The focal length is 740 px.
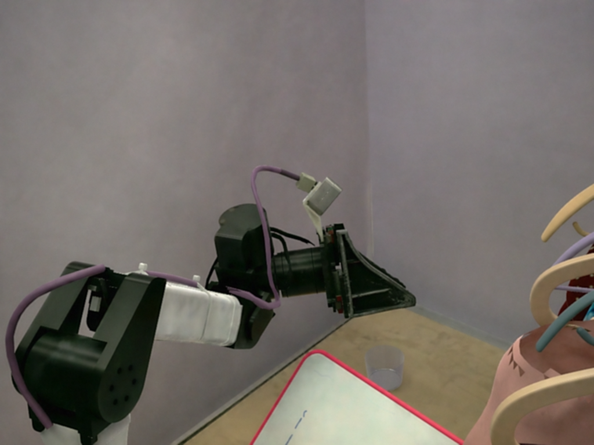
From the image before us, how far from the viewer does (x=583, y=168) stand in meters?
1.022

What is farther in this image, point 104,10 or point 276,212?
point 276,212

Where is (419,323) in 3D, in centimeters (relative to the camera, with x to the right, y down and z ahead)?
(21.2, 17.6, 127.7)

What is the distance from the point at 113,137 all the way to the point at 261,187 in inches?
11.03

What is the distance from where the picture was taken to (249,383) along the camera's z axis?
1226mm

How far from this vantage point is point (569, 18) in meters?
0.953

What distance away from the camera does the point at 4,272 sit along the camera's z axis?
0.847 m

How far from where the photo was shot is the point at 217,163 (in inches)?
40.88

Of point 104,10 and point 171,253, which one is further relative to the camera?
point 171,253

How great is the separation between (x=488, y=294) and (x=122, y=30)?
0.727 meters

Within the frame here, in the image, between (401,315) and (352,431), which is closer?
(352,431)

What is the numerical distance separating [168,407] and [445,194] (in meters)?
0.554

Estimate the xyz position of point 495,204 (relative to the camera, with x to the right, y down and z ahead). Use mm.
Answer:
(310, -28, 1149)

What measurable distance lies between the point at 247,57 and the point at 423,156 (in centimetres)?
35.5

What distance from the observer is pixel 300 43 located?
43.01 inches

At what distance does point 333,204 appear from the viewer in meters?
1.258

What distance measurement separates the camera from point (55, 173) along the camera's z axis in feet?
2.819
